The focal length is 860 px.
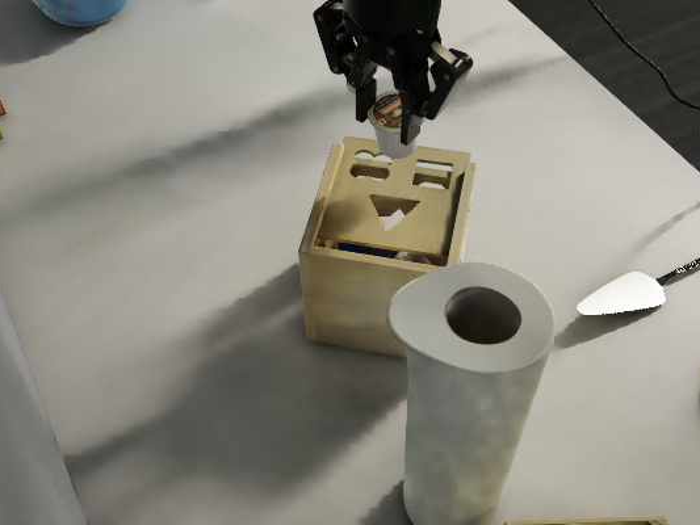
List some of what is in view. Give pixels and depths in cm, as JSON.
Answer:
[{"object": "cake server", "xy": [617, 298], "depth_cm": 87.5}, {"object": "white paper towel roll", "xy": [457, 433], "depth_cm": 58.2}, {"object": "wooden shape sorter cube", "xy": [340, 214], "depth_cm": 79.5}]

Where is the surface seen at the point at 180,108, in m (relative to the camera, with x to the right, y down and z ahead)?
(-0.212, -0.193, 1.080)

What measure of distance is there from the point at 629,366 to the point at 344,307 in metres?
0.287

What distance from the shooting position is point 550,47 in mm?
1145

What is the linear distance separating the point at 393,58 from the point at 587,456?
0.399m

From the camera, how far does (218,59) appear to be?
3.733ft

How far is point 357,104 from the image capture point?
2.428ft

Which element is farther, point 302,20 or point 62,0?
point 302,20

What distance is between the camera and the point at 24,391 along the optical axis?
714 millimetres

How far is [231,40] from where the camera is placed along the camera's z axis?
116.3 centimetres

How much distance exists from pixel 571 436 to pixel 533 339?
0.301 metres

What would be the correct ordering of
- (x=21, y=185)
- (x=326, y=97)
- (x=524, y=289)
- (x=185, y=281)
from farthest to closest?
(x=326, y=97)
(x=21, y=185)
(x=185, y=281)
(x=524, y=289)

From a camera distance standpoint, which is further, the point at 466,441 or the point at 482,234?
the point at 482,234

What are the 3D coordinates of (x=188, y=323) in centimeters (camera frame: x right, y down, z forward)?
(-16.5, 6.2, 87.9)

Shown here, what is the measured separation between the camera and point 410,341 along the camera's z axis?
21.04 inches

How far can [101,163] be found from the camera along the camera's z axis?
102.2cm

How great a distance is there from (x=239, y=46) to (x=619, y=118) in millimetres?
501

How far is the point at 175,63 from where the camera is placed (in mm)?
1134
